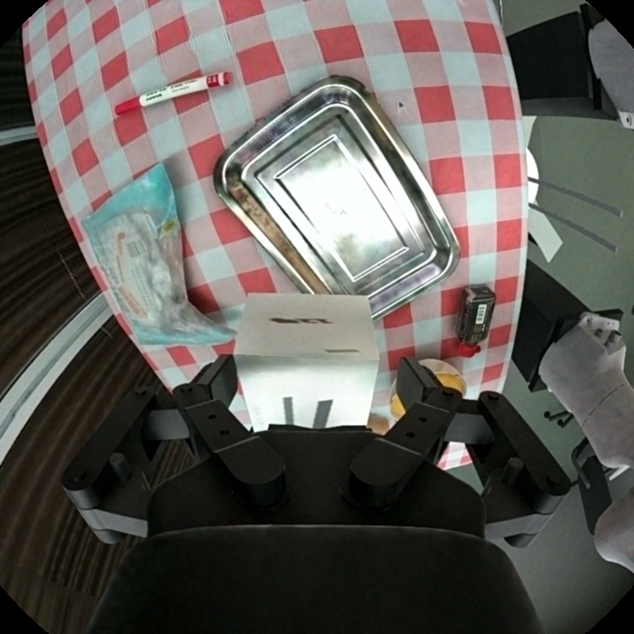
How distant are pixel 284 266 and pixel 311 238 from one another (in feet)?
0.140

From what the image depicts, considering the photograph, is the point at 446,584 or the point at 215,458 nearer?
the point at 446,584

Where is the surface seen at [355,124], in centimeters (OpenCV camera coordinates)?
(3.8, -18.9, 23.5)

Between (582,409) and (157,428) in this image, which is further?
(582,409)

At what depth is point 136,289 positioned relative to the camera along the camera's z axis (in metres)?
0.293

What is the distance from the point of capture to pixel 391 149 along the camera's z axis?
24.0 centimetres

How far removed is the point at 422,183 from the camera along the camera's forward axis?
0.254 m

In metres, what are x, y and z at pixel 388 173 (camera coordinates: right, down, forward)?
(0.073, -0.147, 0.262)

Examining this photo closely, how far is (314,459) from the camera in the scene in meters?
0.069

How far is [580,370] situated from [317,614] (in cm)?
51.6

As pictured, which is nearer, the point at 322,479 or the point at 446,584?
the point at 446,584

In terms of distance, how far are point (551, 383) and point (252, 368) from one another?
522 millimetres

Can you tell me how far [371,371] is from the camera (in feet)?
0.402

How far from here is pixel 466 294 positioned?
0.320m

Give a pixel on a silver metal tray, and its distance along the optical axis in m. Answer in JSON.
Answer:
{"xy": [338, 215], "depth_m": 0.289}

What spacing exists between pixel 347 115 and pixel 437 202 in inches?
5.04

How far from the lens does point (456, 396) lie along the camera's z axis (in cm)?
9.7

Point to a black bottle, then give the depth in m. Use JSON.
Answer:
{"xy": [473, 321], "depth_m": 0.328}

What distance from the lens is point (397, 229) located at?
294 mm
